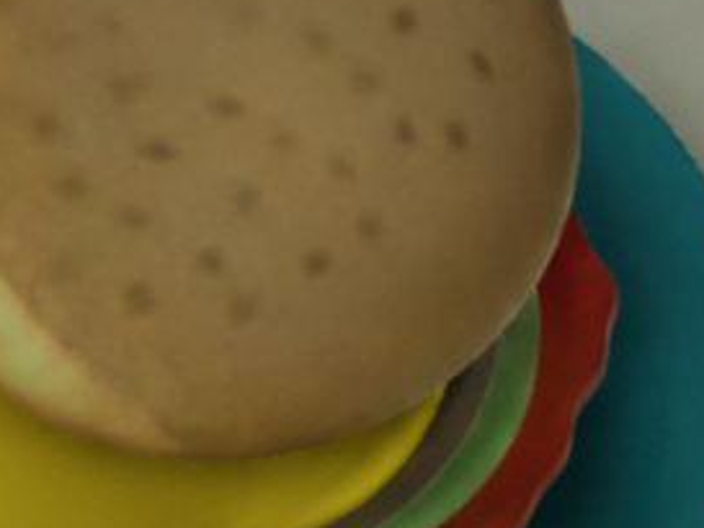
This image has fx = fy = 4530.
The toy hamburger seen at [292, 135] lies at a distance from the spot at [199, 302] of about 17 mm.
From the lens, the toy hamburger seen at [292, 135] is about 397 mm away.
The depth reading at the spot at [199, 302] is 395 mm.
